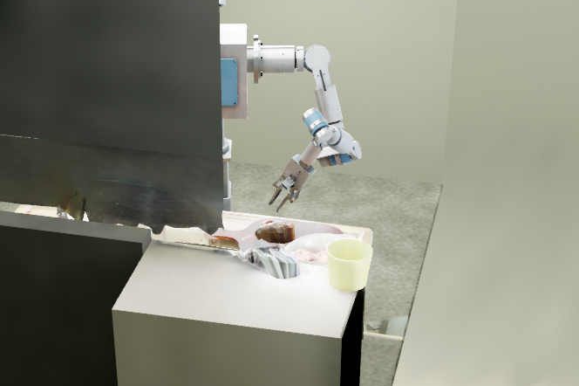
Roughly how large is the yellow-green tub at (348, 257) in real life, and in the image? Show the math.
Physical size ≈ 16.1 cm
Edges: (349, 238), (349, 291)
Size in pixels = 291 - 238 = 53 px
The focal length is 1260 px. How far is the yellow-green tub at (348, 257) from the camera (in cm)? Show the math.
Depth = focal length · physical size / size in pixels = 1260 · 16.1 / 53 = 382.8 cm
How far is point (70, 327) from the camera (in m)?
3.980
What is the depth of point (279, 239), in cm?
423.7
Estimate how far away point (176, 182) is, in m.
3.774
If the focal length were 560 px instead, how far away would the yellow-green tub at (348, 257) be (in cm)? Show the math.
Depth = focal length · physical size / size in pixels = 560 · 16.1 / 53 = 170.1 cm
